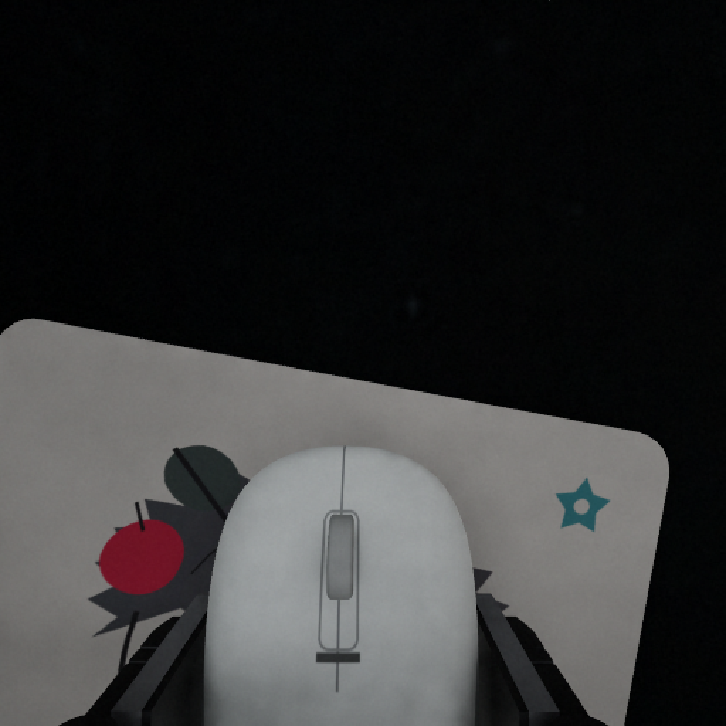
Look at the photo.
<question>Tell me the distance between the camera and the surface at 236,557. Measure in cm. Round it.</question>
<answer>8 cm from the camera.</answer>
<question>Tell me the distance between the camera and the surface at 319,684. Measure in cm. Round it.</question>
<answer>7 cm from the camera.</answer>
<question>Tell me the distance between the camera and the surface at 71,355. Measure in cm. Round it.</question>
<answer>15 cm from the camera.</answer>
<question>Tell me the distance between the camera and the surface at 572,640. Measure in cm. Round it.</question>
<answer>15 cm from the camera.</answer>
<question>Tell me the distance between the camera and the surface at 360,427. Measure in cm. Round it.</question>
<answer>15 cm from the camera.</answer>
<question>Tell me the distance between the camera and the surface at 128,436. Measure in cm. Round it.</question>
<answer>15 cm from the camera.</answer>
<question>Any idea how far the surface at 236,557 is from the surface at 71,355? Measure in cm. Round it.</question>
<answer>About 12 cm apart.</answer>
